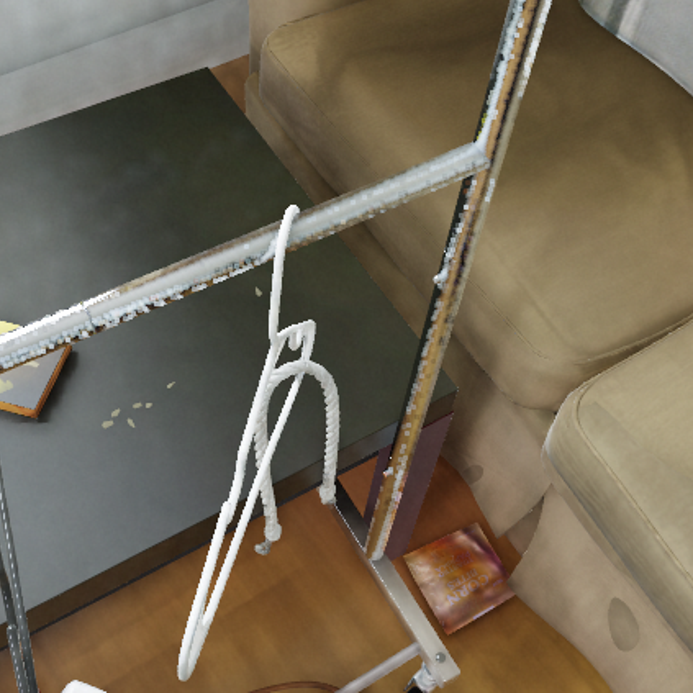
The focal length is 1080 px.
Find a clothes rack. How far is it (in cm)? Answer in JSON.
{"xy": [521, 51], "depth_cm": 69.9}
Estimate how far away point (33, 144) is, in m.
1.284
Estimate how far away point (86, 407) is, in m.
1.097
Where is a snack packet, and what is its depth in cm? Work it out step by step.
Location: (479, 585)
Endpoints: (439, 539), (483, 614)
Apparent span = sqrt((483 - 439)**2 + (614 - 539)**2) = 87 px
Physical span ~ 12.1 cm
Distance from the camera = focal length * physical span / apparent span = 1080 * 12.1 / 87 = 150.2 cm
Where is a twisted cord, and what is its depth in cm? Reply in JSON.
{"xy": [262, 444], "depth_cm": 100.7}
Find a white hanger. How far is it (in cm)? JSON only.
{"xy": [200, 623], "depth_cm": 68.2}
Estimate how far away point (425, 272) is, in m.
1.328
